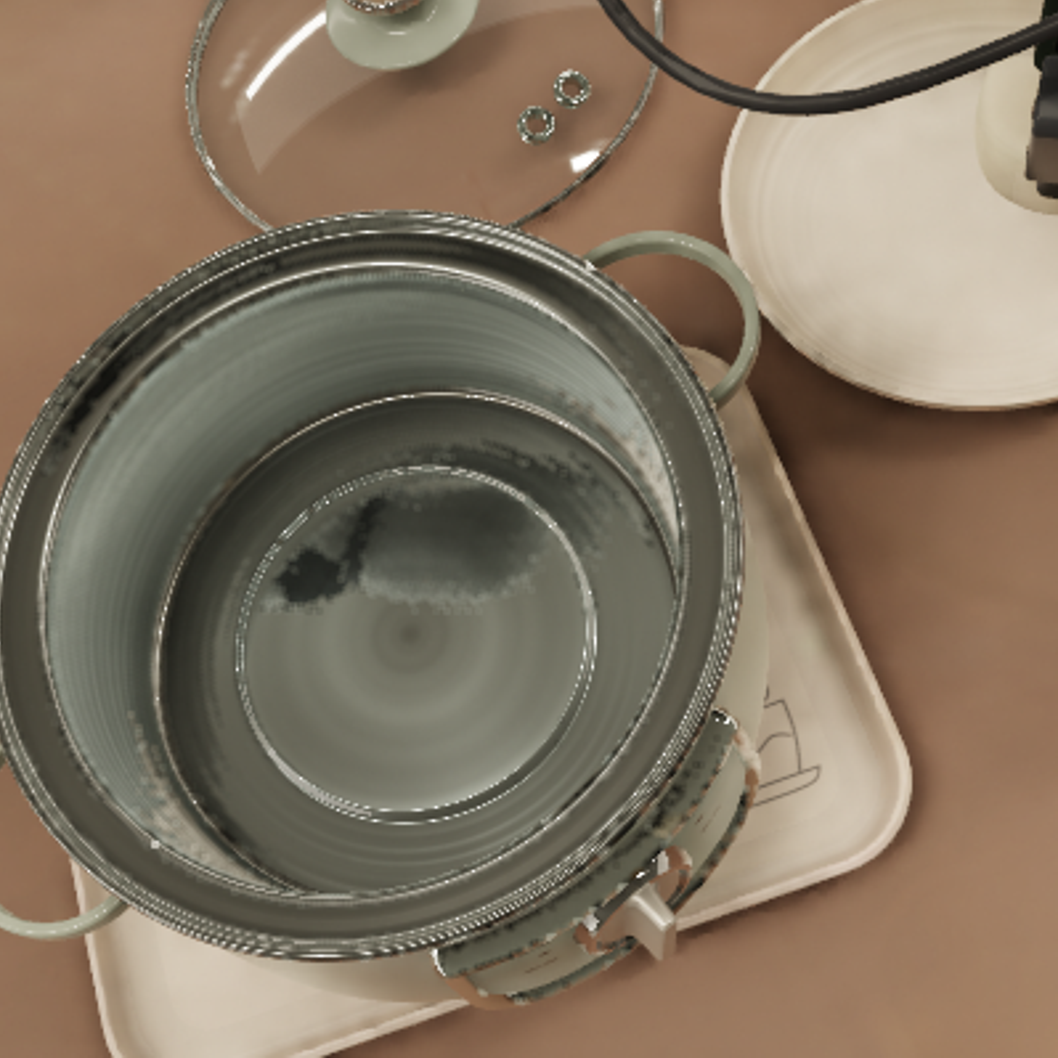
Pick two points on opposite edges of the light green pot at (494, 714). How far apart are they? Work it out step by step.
Real size ≈ 25.2 cm
Edge pixels: (339, 994), (408, 209)
Apparent size = √((408 - 339)² + (994 - 209)²) = 788 px
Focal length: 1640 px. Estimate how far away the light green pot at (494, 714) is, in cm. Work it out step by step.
Depth = focal length × real size / apparent size = 1640 × 25.2 / 788 = 52.4 cm
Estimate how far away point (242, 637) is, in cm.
59.7
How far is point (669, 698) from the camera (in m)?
0.472
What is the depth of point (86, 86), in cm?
79.6
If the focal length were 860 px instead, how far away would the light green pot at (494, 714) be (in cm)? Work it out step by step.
Depth = focal length × real size / apparent size = 860 × 25.2 / 788 = 27.5 cm
